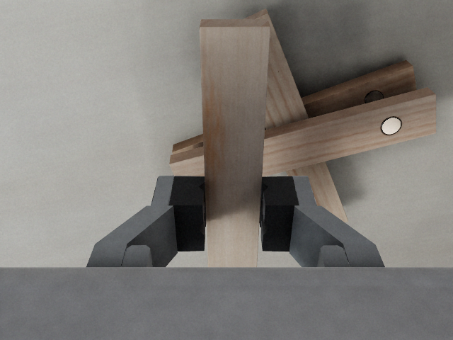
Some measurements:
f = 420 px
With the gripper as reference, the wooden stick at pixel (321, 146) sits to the right.
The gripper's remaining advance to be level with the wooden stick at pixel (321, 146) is 0.03 meters.
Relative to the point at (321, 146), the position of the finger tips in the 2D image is lower.
